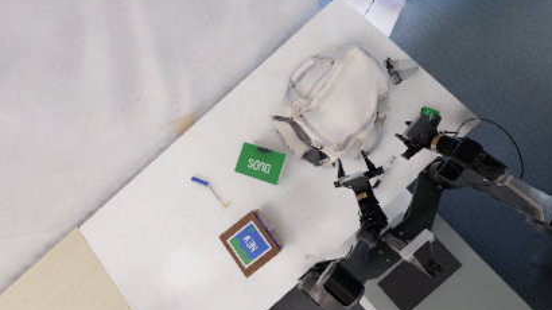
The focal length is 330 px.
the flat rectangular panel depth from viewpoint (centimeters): 116
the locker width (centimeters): 18
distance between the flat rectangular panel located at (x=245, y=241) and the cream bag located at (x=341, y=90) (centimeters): 63
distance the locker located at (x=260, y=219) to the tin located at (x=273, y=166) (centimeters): 20
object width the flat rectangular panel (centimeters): 12
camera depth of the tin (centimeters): 124
